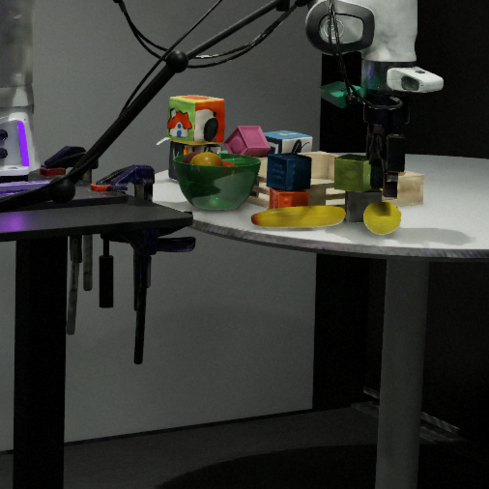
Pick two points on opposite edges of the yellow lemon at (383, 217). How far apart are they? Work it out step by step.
Real size ≈ 6.1 cm
Edge pixels: (363, 217), (401, 217)
Size in the image = 401 − 363 = 38 px
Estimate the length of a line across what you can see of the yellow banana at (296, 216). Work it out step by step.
Real size ≈ 16.3 cm
Edge pixels: (251, 218), (344, 215)
Size in the image = √((344 − 251)² + (218 − 215)²) = 93 px
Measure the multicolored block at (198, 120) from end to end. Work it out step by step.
Real size ≈ 10.7 cm
Edge pixels: (167, 120), (225, 120)
Size in the image = 225 − 167 = 58 px
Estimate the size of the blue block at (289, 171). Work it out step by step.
Real size ≈ 7.5 cm
Edge pixels: (266, 170), (311, 173)
Size in the image = √((311 − 266)² + (173 − 170)²) = 45 px
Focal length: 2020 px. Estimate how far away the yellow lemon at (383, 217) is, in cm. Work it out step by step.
Distance from the camera = focal length × real size / size in the image = 2020 × 6.1 / 38 = 324.3 cm
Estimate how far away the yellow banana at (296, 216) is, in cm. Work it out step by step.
Distance from the camera = focal length × real size / size in the image = 2020 × 16.3 / 93 = 354.0 cm
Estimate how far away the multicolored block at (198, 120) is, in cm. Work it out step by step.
Distance from the camera = focal length × real size / size in the image = 2020 × 10.7 / 58 = 372.7 cm
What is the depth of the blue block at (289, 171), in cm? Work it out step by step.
Distance from the camera = focal length × real size / size in the image = 2020 × 7.5 / 45 = 336.7 cm
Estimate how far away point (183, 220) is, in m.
3.163
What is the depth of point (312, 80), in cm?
479.2
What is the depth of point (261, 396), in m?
4.859
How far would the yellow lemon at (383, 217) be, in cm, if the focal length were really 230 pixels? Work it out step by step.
Distance from the camera = focal length × real size / size in the image = 230 × 6.1 / 38 = 36.9 cm
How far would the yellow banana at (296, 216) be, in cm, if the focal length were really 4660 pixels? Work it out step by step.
Distance from the camera = focal length × real size / size in the image = 4660 × 16.3 / 93 = 816.8 cm
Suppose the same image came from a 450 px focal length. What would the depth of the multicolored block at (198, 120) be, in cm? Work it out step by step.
Distance from the camera = focal length × real size / size in the image = 450 × 10.7 / 58 = 83.0 cm
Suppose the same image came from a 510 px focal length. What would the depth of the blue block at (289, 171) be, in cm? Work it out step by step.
Distance from the camera = focal length × real size / size in the image = 510 × 7.5 / 45 = 85.0 cm
